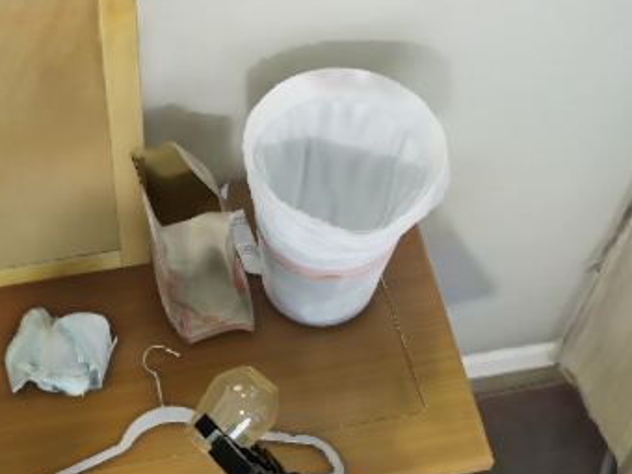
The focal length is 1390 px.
What does the plastic bin at (370, 145) measure across?
1) 0.44 m
2) 0.81 m
3) 0.13 m
4) 0.24 m
4
From where this photo was taken, how far away is the light blue cloth at (56, 363)?
1) 4.30 m
2) 1.90 m
3) 2.85 m
4) 6.47 m
2
Length of the straight line joining the brown paper bag at (196, 231) and the clear stemless glass at (250, 400)?
1) 0.23 m
2) 0.34 m
1
Compute the depth of the brown paper bag at (196, 231) in camera coordinates.
1) 1.72 m
2) 0.39 m
3) 0.64 m
4) 1.05 m
1
